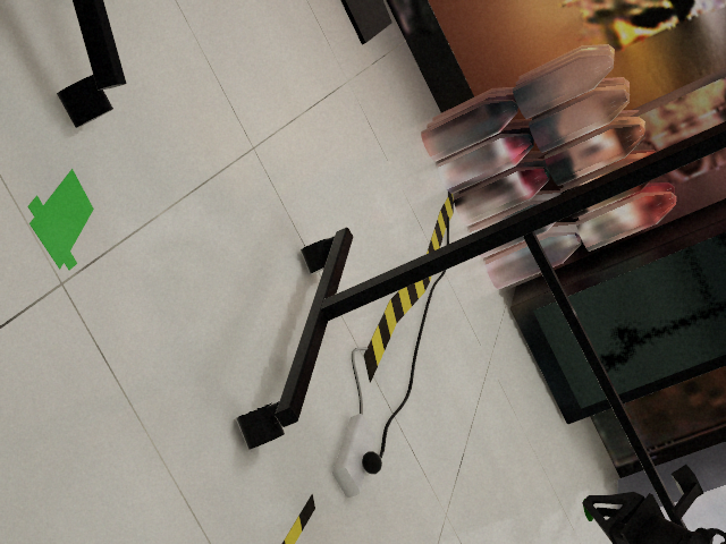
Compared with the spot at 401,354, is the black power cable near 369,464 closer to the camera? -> yes
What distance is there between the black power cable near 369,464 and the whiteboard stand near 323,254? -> 0.41 m
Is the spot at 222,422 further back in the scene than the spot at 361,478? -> no
